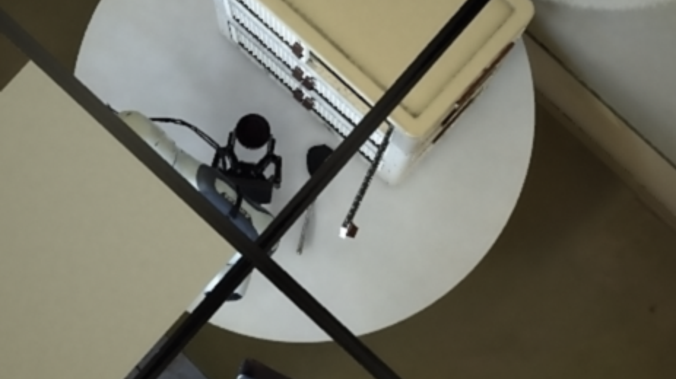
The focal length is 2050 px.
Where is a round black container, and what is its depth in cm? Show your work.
Position in the image: (257, 127)
Edge pixels: (235, 131), (270, 131)
Size in the image = 270 - 235 = 35 px
Actual size ≈ 6.6 cm
Depth = focal length * actual size / size in the image = 2050 * 6.6 / 35 = 386.6 cm
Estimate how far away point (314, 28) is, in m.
3.253
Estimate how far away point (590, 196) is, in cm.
478.9
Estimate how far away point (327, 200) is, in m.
4.035
